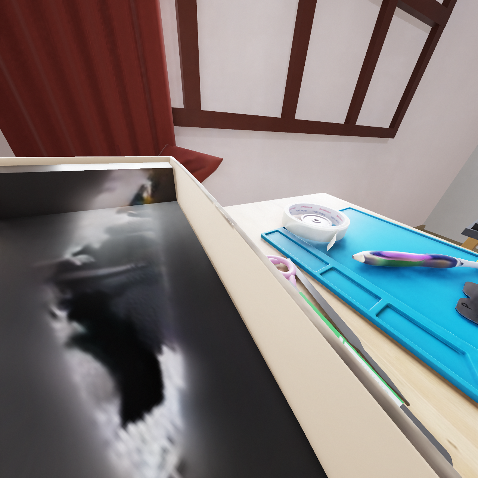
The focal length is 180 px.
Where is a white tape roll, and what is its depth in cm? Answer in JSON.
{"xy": [315, 209], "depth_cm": 31.6}
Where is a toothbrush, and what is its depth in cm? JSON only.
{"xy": [366, 257], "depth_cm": 20.7}
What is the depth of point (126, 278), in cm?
9.7
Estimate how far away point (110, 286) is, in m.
0.09
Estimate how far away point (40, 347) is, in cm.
6.7
